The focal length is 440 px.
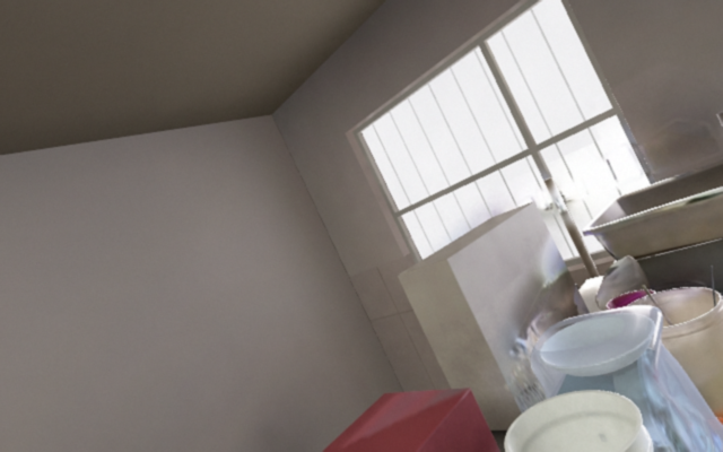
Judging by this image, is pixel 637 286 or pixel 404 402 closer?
pixel 404 402

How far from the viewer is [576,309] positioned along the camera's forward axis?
1084mm

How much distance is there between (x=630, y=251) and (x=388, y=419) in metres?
0.760

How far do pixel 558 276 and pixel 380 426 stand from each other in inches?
25.47

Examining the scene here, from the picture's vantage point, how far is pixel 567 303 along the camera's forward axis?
1.064 metres

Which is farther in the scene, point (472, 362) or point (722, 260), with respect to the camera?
point (722, 260)

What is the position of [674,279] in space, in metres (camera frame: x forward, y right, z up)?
(1.016, 0.724, -0.124)

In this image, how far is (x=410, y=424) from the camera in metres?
0.622

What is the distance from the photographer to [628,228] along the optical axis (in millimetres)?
1041

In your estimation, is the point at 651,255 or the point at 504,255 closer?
the point at 504,255

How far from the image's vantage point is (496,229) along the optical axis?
96.3 centimetres

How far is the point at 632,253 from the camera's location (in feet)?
3.481

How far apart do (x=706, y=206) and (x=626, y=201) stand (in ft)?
1.216

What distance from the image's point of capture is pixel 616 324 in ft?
2.050

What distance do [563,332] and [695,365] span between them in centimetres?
16.7

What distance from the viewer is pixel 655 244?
1.024 metres

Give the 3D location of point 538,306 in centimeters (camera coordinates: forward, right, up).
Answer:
(96.9, 38.9, -17.8)
